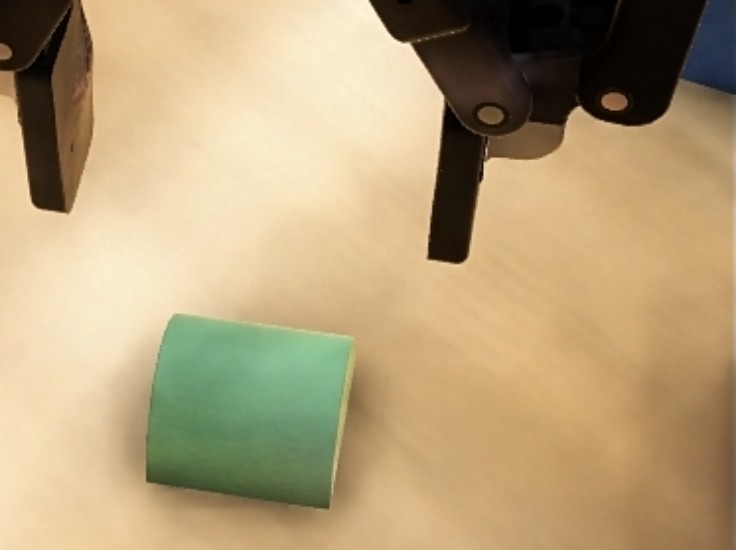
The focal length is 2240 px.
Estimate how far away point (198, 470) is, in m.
0.43
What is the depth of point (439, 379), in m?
0.45
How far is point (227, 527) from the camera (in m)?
0.43
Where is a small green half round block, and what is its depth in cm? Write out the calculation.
Location: (237, 424)
Opposite edges: (152, 394), (342, 423)
Span in pixels = √((342 - 152)² + (423 - 394)²) = 192 px
Real span ≈ 3.7 cm
Depth = focal length × real span / span in pixels = 2240 × 3.7 / 192 = 43.2 cm
